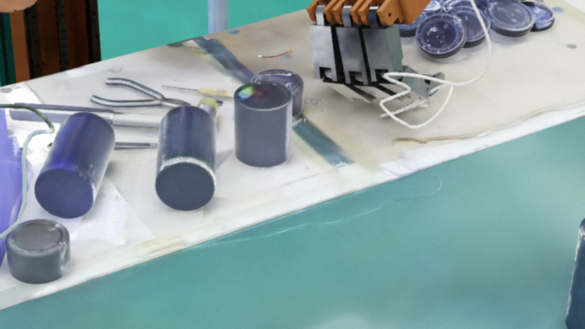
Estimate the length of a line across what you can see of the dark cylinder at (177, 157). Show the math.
Physical size ~ 6.3 cm
Edges: (157, 157), (215, 158)
Size in the image = sqrt((215 - 157)**2 + (158 - 157)**2) = 58 px
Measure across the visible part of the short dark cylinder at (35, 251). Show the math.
Physical size ~ 6.3 cm
Edges: (6, 254), (70, 248)
Size in the image = sqrt((70 - 6)**2 + (254 - 248)**2) = 64 px
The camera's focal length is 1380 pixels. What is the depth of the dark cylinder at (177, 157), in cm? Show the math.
Distance from the camera = focal length * physical size / size in the image = 1380 * 6.3 / 58 = 149.9 cm
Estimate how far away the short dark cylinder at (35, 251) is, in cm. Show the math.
Distance from the camera = focal length * physical size / size in the image = 1380 * 6.3 / 64 = 135.8 cm
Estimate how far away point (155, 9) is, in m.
3.51
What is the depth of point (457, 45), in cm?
173.9
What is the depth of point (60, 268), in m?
1.36
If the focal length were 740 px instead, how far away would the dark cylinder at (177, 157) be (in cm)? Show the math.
Distance from the camera = focal length * physical size / size in the image = 740 * 6.3 / 58 = 80.4 cm
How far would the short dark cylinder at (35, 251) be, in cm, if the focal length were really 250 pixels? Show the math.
Distance from the camera = focal length * physical size / size in the image = 250 * 6.3 / 64 = 24.6 cm
